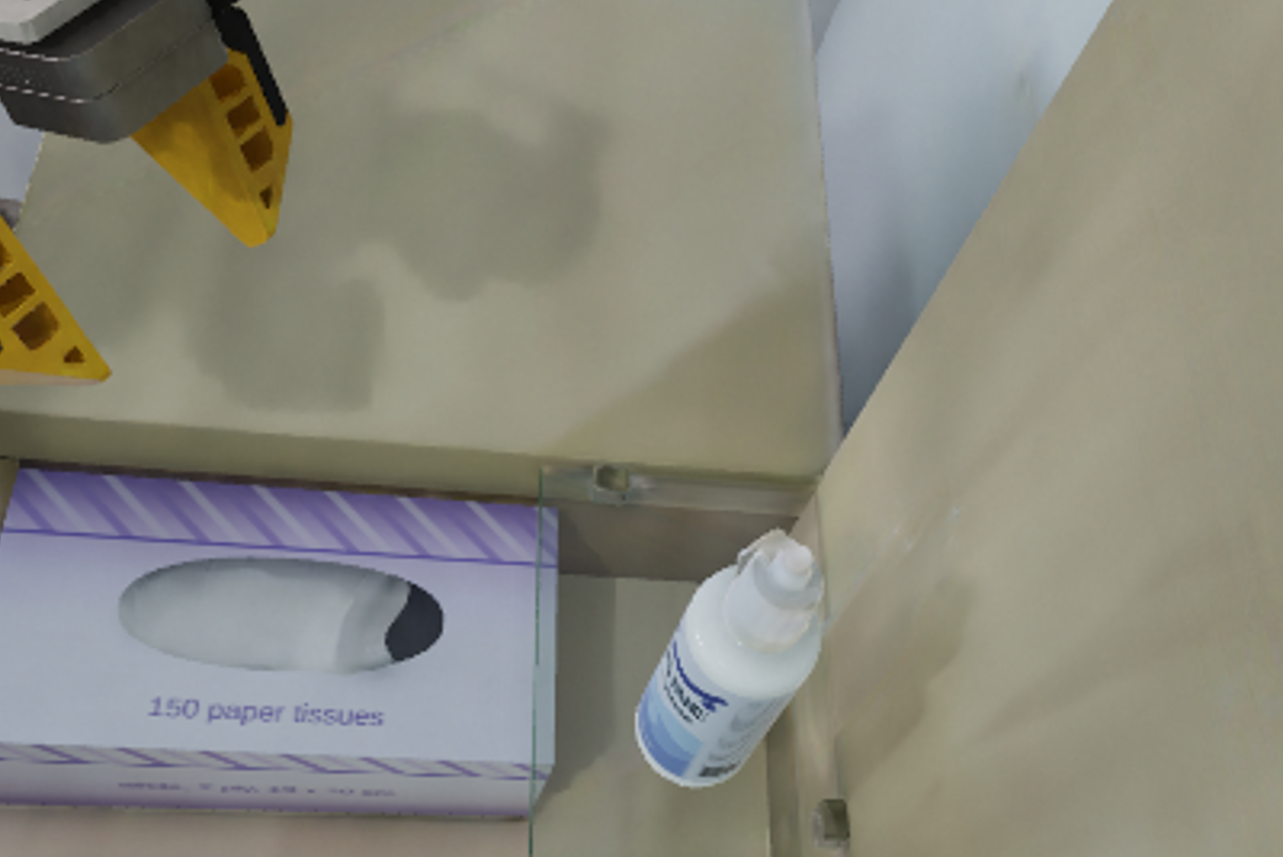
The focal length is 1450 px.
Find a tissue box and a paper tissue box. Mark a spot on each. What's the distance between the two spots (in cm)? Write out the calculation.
Tissue box: at (370, 746), depth ≈ 53.2 cm
Paper tissue box: at (222, 605), depth ≈ 55.2 cm
Difference in the image plane ≈ 7.7 cm
Depth difference = 55.2 − 53.2 = 2.0 cm
Total distance = √(difference in the image plane² + depth difference²) = √(7.7² + 2.0²) = 8.0 cm
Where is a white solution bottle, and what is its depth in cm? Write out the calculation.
Location: (720, 704)
Opposite edges: (665, 651), (778, 715)
Size in the image = √((778 − 665)² + (715 − 651)²) = 130 px
Actual size ≈ 4.2 cm
Depth = focal length × actual size ÷ size in the image = 1450 × 4.2 ÷ 130 = 46.8 cm
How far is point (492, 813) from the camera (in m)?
0.59
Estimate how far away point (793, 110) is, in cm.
72.6
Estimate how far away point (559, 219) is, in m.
0.65
